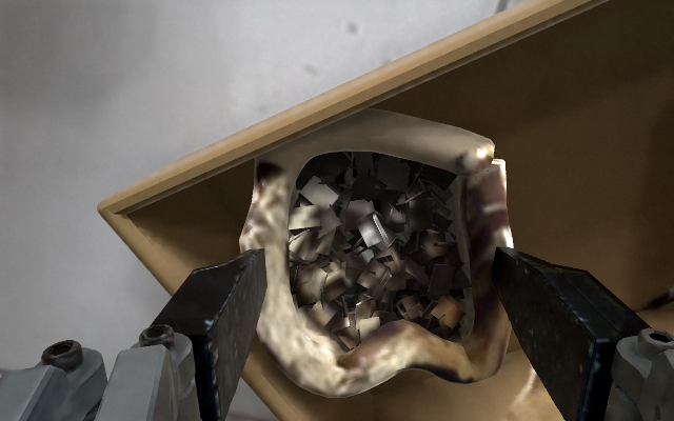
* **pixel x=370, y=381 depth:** 13.4cm
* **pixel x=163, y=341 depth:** 6.8cm
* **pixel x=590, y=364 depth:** 7.6cm
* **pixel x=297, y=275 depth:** 14.2cm
